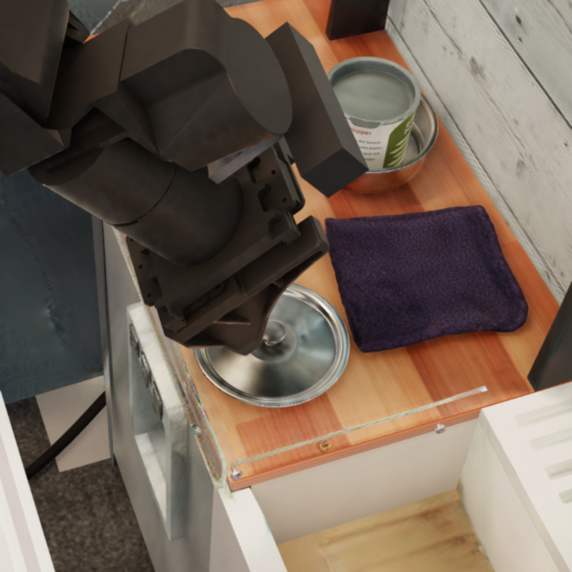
Query: is the purple cloth at 395,290 closer than 500 mm to the camera
Format: JSON
Result: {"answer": false}
Query: camera to the surface at 74,136 distance pls
In millimetres, please. Format: JSON
Result: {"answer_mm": 624}
Query: Determine the distance from the purple cloth at 395,290 to the surface at 74,136. In millimetres, please. Format: JSON
Result: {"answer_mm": 285}
Query: I'd like to know how much farther the surface at 258,223 is than the surface at 13,45 from where the camera is. In millimetres, please. Format: JSON
Result: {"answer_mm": 110}
Query: Give me the range from the camera to the surface at 100,480. In millimetres, please. Format: JSON
Result: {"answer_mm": 1353}
